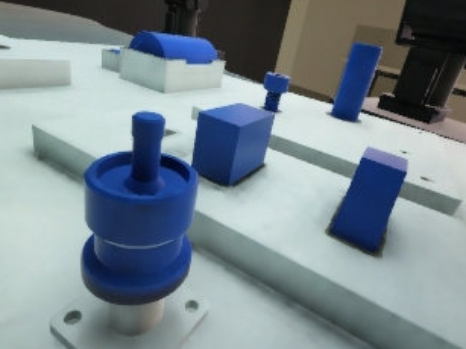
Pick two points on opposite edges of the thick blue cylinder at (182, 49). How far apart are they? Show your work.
Real span ≈ 6.2 cm
Edges: (130, 42), (216, 54)
Span in the image = √((216 - 130)² + (54 - 42)²) = 87 px
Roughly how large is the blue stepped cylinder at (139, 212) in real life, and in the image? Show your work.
Real span ≈ 2.3 cm
Edges: (136, 304), (143, 110)
Span in the image = √((143 - 136)² + (304 - 110)²) = 194 px
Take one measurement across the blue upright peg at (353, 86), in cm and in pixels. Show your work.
Real span ≈ 4.1 cm
Edges: (343, 119), (368, 44)
Span in the image = √((368 - 343)² + (119 - 44)²) = 79 px
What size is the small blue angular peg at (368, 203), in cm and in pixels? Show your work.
Real span ≈ 2.2 cm
Edges: (352, 242), (390, 153)
Span in the image = √((390 - 352)² + (242 - 153)²) = 97 px
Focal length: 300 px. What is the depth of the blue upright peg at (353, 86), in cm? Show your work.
Depth = focal length · real span / span in the image = 300 · 4.1 / 79 = 15.6 cm
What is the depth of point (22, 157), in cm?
8.5
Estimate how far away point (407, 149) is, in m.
0.140
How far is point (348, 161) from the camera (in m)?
0.109
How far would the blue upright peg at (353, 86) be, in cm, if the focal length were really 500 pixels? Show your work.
Depth = focal length · real span / span in the image = 500 · 4.1 / 79 = 25.9 cm
